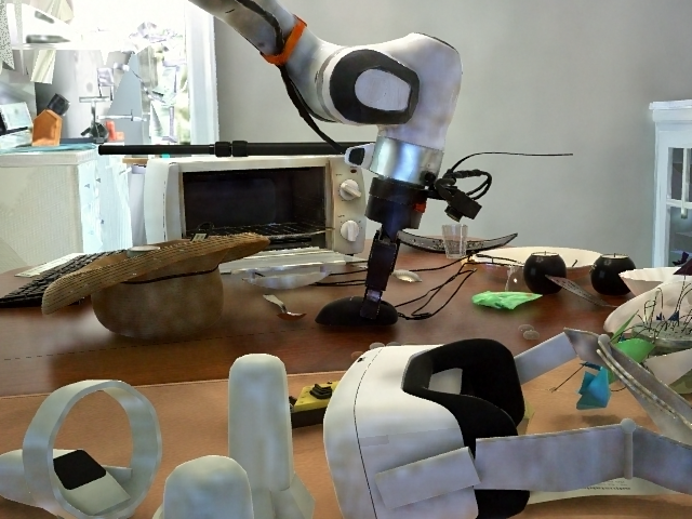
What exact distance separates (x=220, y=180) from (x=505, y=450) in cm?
128.3

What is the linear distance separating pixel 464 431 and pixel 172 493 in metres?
0.212

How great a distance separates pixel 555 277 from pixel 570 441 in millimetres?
794

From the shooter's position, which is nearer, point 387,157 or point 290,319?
point 387,157

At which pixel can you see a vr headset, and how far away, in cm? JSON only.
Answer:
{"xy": [388, 457], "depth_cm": 50.7}

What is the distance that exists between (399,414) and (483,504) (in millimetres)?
72

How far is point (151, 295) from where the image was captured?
3.390 ft

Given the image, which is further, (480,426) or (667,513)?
(667,513)

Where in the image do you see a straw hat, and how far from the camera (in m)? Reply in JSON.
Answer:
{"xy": [167, 296], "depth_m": 1.038}

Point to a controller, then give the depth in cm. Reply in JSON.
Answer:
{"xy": [119, 496], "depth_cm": 56.6}

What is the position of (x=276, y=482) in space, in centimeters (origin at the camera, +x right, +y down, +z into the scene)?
(-4.1, 13.2, 50.3)

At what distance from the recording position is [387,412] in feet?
1.703

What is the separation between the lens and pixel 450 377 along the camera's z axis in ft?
2.040

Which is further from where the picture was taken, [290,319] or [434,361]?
[290,319]

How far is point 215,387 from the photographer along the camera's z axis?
87.0 cm

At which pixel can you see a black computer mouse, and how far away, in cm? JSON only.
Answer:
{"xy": [344, 314], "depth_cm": 109.2}

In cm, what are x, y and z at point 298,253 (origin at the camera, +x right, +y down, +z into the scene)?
(-8.5, -1.1, 155.2)

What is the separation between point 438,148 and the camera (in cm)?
105.9

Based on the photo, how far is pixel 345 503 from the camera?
1.702 ft

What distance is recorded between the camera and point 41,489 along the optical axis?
0.523 meters

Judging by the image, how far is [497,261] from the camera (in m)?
1.510
